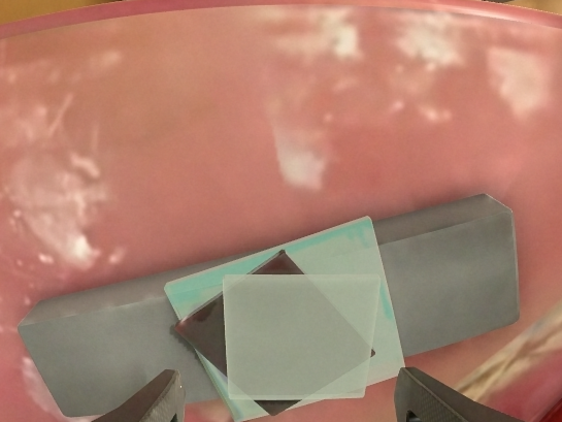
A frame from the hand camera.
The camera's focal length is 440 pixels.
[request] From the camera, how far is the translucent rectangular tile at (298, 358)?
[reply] ~15.1 centimetres
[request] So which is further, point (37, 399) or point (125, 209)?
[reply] Point (37, 399)
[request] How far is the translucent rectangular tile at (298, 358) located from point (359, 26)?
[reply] ~12.1 centimetres
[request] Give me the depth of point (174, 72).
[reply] ~15.1 centimetres
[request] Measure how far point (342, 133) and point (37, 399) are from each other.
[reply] ~20.2 centimetres
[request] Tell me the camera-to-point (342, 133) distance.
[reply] ~16.0 centimetres
